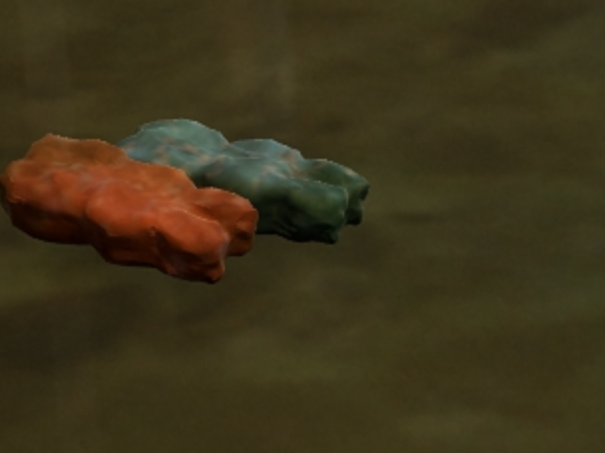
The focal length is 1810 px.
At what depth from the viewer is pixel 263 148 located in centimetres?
21.8

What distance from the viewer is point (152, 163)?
0.215 meters

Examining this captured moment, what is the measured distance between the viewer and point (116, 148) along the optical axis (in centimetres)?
21.7

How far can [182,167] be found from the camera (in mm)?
215

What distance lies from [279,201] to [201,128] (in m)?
0.018

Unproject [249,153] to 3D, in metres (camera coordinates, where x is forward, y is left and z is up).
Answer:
(0.217, 0.006, 0.009)

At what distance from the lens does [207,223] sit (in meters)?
0.204

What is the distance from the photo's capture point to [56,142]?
21.8 centimetres

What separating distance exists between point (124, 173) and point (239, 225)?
1.6 cm

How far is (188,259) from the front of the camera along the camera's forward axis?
0.665 feet

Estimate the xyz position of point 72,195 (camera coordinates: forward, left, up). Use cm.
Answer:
(21.0, 2.6, 0.3)

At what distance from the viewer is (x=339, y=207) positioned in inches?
8.25

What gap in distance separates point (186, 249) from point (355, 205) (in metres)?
0.023
